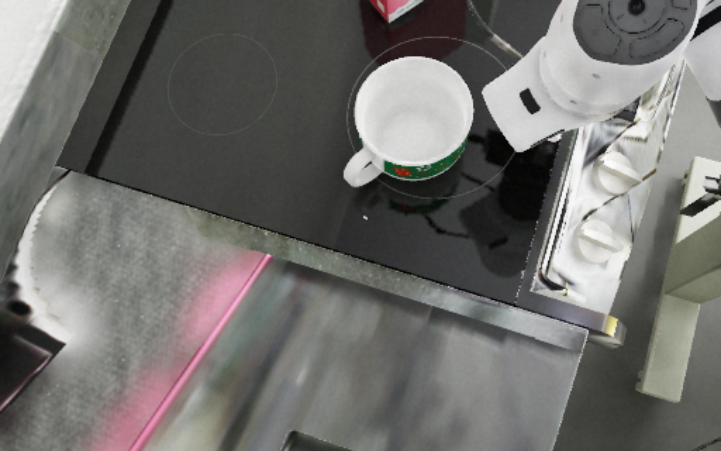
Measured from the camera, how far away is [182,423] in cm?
73.3

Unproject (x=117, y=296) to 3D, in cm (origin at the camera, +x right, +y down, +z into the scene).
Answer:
(-27.4, 8.0, 77.6)

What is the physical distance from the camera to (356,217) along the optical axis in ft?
2.530

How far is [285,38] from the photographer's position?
33.01 inches

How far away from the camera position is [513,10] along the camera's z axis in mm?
823

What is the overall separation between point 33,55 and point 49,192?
0.532 feet

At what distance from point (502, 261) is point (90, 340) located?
463mm

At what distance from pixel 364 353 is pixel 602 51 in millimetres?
421

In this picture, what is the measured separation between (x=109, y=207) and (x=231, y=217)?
0.150 metres

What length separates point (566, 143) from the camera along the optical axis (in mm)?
774

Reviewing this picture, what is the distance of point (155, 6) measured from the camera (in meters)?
0.873

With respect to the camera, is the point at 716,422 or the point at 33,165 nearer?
the point at 33,165

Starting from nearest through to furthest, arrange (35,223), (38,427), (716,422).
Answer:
(38,427) < (35,223) < (716,422)

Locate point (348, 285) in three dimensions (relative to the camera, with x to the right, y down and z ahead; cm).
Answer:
(-1.3, 6.6, 75.8)

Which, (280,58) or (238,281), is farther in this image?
(280,58)

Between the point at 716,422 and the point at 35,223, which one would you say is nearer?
the point at 35,223

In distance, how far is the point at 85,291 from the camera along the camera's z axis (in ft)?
2.562

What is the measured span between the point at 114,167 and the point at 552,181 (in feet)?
1.663

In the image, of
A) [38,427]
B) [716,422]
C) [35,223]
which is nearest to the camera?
[38,427]

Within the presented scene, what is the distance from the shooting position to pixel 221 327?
0.757 meters

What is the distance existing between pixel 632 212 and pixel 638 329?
91.9 cm

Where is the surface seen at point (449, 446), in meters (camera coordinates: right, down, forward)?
(0.092, 0.226, 0.705)

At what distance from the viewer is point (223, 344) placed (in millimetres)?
752
